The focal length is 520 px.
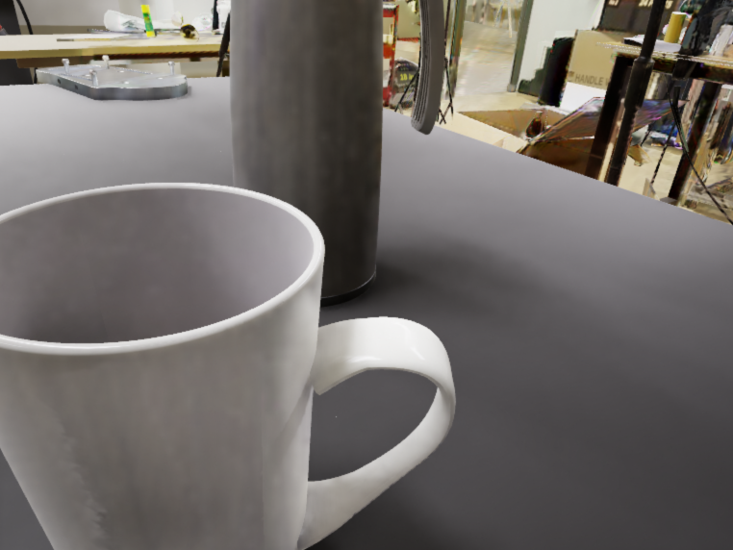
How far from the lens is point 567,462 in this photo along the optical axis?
9.20 inches

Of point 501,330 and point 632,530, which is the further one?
point 501,330

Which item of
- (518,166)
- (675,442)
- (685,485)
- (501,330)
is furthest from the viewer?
(518,166)

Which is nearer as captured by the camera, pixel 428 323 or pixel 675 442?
pixel 675 442

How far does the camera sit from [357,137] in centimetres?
29.3

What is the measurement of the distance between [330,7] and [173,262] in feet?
0.533

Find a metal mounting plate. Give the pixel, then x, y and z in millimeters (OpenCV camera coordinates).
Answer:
(128, 85), at (-387, -309, 846)

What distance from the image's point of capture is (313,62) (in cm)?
26.5

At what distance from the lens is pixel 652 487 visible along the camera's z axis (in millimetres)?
224

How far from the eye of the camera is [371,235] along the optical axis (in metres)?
0.337

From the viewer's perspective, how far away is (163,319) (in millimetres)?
175

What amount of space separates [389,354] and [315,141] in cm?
18.2

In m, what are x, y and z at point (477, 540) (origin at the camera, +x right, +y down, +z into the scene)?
(0.042, 0.101, 0.198)

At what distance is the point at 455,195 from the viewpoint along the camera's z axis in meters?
0.531

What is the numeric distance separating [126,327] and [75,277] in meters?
0.025

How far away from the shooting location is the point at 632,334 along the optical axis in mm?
327

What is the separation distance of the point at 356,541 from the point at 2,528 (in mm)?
130

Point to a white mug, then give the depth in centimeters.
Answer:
(114, 290), 16.2 centimeters

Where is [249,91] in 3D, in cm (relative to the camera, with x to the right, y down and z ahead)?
(-6.3, -9.8, 27.9)
